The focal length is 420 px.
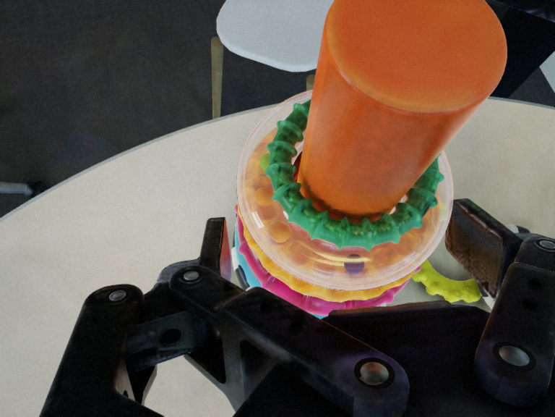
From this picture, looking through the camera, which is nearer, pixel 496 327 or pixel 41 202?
pixel 496 327

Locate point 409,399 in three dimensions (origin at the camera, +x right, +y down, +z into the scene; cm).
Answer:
(2.4, 3.4, 7.5)

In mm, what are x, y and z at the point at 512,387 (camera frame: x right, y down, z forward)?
(40, 30, 70)

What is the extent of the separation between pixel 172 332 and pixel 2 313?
7.84 inches

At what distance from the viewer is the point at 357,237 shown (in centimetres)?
13.7

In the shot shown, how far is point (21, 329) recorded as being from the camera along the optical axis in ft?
0.814

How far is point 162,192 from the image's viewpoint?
280 millimetres

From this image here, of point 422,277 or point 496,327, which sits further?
point 422,277

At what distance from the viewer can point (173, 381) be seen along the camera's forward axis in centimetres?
24.2

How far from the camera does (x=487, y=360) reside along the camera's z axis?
0.243ft

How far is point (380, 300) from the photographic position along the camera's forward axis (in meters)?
0.188

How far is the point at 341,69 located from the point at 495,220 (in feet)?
0.282

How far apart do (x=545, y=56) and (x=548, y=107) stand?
12.77 inches

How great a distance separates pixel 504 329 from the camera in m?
0.081

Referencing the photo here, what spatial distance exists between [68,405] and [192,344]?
0.138 ft

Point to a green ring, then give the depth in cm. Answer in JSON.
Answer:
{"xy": [288, 190], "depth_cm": 14.1}

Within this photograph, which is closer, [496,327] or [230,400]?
[496,327]

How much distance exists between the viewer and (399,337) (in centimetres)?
9.0
